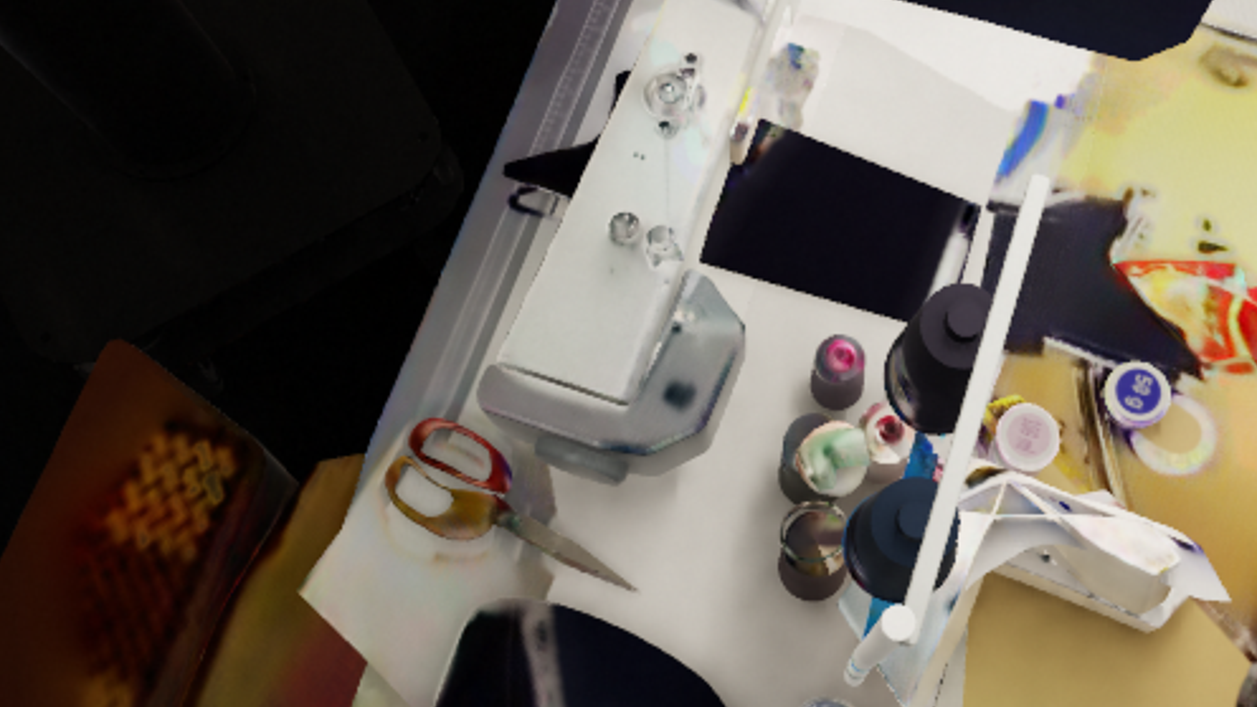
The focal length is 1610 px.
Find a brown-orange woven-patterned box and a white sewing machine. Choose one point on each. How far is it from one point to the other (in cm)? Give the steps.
Brown-orange woven-patterned box: pixel (102, 561), depth ≈ 167.6 cm
White sewing machine: pixel (721, 44), depth ≈ 141.9 cm
Offset in the image plane ≈ 84.0 cm
Depth offset = 167.6 − 141.9 = 25.7 cm
Straight-line distance = √(offset in the image plane² + depth offset²) = √(84.0² + 25.7²) = 87.8 cm
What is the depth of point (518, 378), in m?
1.319
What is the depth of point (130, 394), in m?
1.735
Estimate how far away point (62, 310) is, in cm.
187.5
